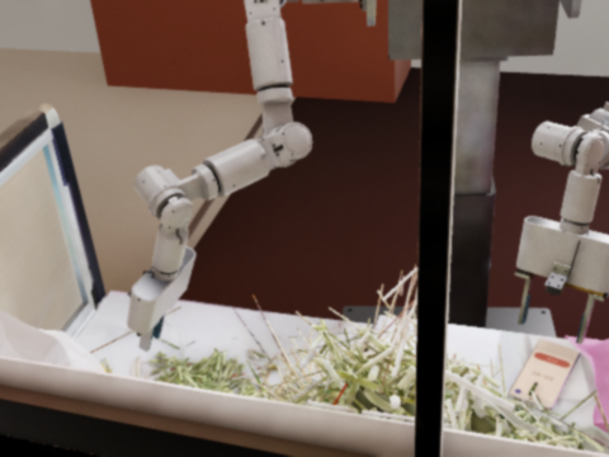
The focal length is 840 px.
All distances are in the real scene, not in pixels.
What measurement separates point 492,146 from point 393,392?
0.794 m

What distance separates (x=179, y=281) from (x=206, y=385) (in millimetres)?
194

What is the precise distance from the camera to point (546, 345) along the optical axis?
1556mm

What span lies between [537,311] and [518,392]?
0.936 meters

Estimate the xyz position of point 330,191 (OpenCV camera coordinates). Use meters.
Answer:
(0.108, -0.156, 3.512)

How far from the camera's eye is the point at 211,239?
10.706 feet

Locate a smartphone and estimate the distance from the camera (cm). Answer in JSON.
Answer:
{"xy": [547, 356], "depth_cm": 153.3}

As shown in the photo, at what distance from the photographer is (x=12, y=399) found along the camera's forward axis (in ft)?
3.594

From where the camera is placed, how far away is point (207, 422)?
3.419 feet

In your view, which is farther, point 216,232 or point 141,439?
point 216,232

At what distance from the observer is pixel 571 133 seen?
140.3 cm

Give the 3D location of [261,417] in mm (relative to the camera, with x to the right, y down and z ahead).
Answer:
(-51, 225, 1006)

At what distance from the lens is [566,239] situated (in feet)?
4.689

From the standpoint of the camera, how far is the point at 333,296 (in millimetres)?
2921

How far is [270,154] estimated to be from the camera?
1.482m

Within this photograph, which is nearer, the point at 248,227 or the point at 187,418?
the point at 187,418

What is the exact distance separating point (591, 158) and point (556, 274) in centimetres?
20.6

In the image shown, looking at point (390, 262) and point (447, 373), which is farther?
point (390, 262)
